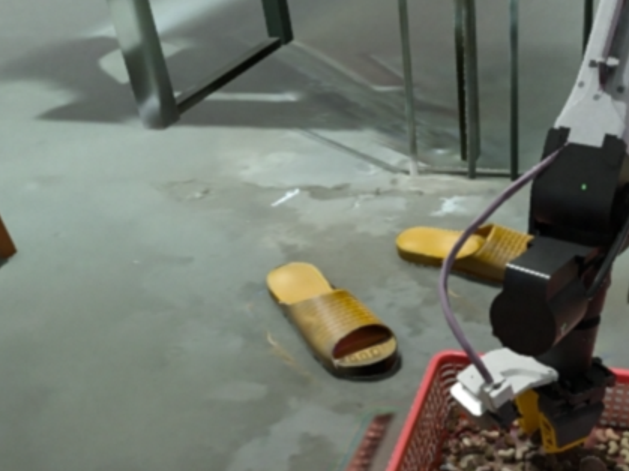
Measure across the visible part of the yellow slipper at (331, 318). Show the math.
Real span ~ 8.7 cm
Endpoints: (306, 344), (355, 295)
Span in the image = sqrt((355 - 306)**2 + (344 - 295)**2) = 69 px
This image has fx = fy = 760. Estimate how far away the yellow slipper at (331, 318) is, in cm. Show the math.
Distance = focal length * real span / span in the image = 760 * 8.7 / 69 = 95.8 cm
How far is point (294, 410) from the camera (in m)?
0.872
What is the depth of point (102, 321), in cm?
105.5
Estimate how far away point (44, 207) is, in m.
1.373
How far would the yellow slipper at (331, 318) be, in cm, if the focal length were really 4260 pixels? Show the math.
Distance = focal length * real span / span in the image = 4260 * 8.7 / 69 = 537.1 cm
